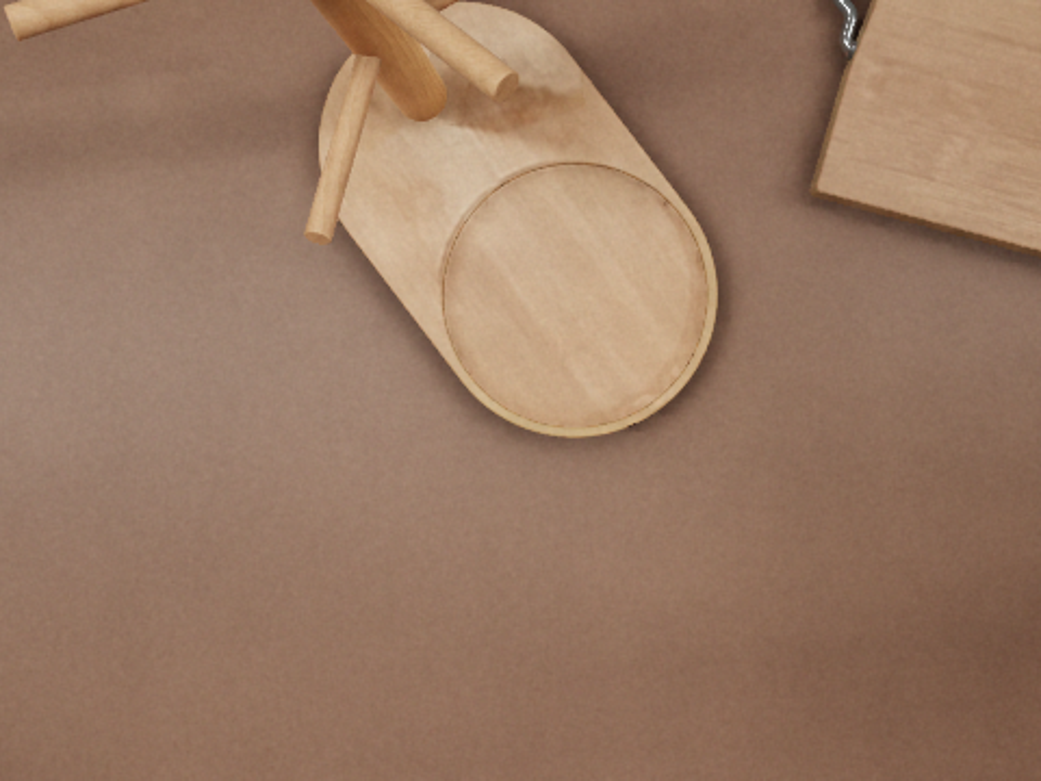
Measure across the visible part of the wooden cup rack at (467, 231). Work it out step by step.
Actual size ≈ 13.0 cm
Edges: (399, 298), (596, 88)
Size in the image = √((596 - 399)² + (298 - 88)²) = 288 px
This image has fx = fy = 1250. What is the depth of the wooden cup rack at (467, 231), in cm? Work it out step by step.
Depth = focal length × actual size / size in the image = 1250 × 13.0 / 288 = 56.4 cm
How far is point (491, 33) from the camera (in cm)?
56.6
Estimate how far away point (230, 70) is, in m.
0.592
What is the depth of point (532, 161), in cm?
56.7
